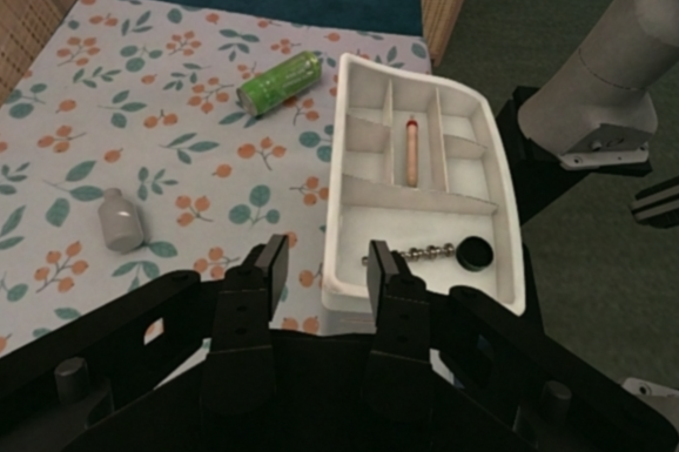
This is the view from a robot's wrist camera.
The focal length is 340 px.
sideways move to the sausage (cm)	7.3 right
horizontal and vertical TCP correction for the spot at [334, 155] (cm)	0.2 right / 3.4 up
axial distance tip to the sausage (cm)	16.8
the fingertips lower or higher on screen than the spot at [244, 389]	higher
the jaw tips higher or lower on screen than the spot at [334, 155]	lower
